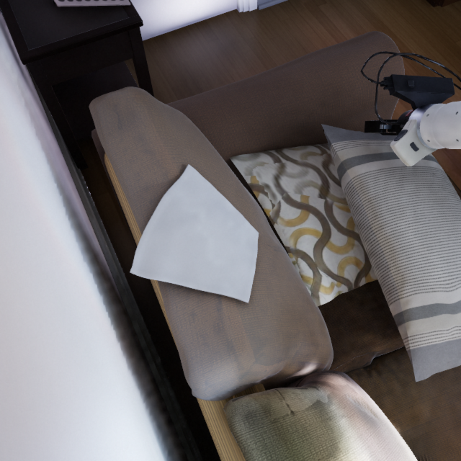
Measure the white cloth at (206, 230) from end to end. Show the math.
Actual size ~ 22.1 cm
Opposite edges: (151, 217), (257, 243)
Size in the image = sqrt((257 - 151)**2 + (243 - 217)**2) = 109 px
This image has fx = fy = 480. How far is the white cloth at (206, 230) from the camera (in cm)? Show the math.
Depth = focal length * actual size / size in the image = 480 * 22.1 / 109 = 97.3 cm
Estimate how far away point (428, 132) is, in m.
0.939
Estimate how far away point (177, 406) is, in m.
1.570
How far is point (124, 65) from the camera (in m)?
2.124
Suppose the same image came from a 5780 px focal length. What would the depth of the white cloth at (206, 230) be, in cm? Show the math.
Depth = focal length * actual size / size in the image = 5780 * 22.1 / 109 = 1171.9 cm
